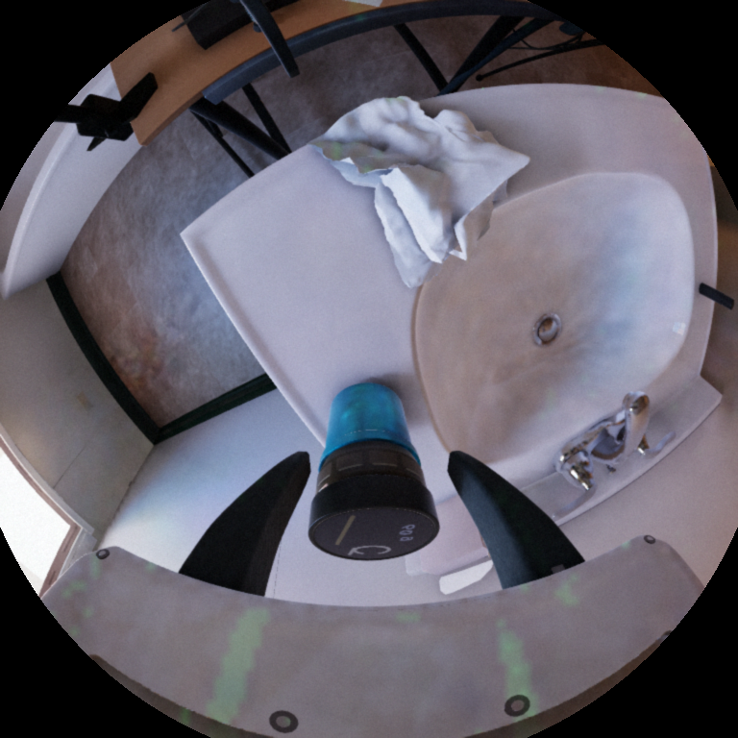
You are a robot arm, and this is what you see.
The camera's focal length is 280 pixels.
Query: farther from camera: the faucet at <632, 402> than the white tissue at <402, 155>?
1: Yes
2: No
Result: 1
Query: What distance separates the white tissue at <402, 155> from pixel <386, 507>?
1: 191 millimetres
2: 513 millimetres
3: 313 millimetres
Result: 1
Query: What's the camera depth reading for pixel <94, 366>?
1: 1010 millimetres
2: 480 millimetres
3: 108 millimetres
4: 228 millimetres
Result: 1
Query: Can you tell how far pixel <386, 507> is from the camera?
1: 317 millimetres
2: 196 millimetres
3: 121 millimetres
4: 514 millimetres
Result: 3
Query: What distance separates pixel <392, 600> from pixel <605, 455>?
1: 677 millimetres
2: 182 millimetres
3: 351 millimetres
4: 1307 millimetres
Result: 3
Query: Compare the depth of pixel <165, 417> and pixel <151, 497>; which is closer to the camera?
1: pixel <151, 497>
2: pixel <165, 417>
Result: 1
